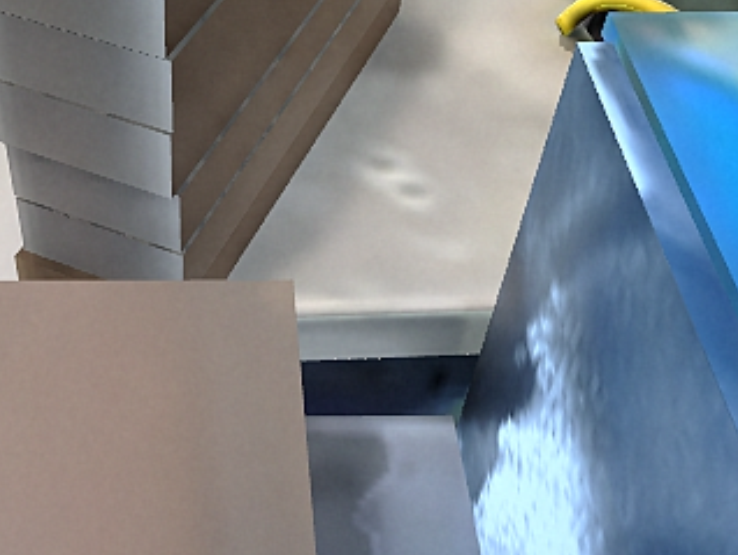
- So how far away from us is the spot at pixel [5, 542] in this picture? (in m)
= 0.12
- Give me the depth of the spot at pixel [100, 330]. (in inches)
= 6
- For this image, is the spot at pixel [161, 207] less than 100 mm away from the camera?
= no
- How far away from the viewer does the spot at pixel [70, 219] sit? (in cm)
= 25
